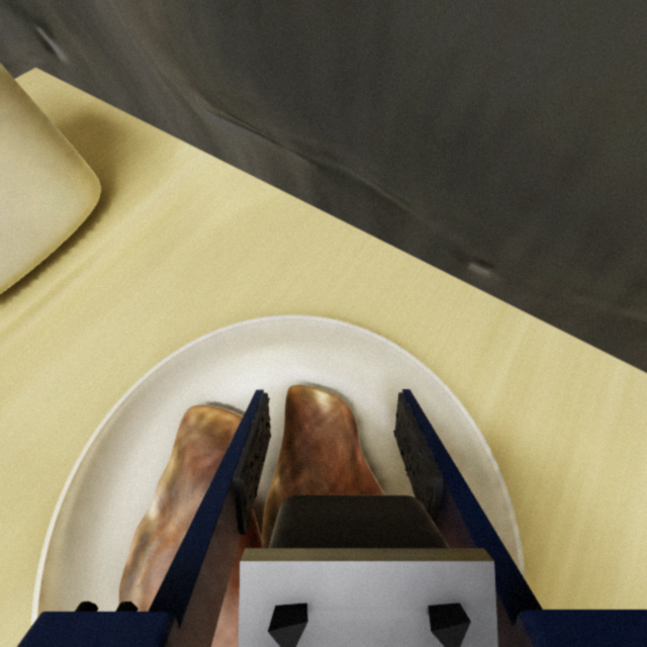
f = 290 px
From the surface at <277, 483> to the surface at <377, 302> it is 13.4 cm.
The surface at <40, 453> lies at a distance from the surface at <140, 293> of about 11.5 cm.
The segment joining the surface at <187, 449> and the surface at <254, 276> has a length of 12.7 cm.
Comparing how far the surface at <140, 293> and the surface at <543, 593> are from the camera, the nearer is the surface at <543, 593>.
Of the surface at <187, 449> and the surface at <377, 302>, the one nearer the lens is the surface at <187, 449>.
From where the picture was taken, the surface at <277, 483> is about 15.0 cm away.
The depth at the surface at <254, 276> is 22.7 cm.
Along the camera's viewing axis, the surface at <40, 453> is 17.8 cm out.
